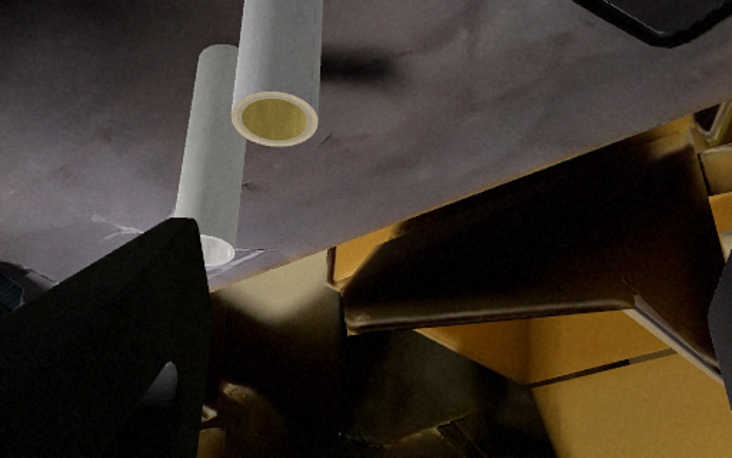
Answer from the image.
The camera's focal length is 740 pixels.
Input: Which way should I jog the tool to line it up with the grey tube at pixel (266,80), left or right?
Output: Left
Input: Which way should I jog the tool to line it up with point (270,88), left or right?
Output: Left
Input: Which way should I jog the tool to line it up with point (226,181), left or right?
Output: Left
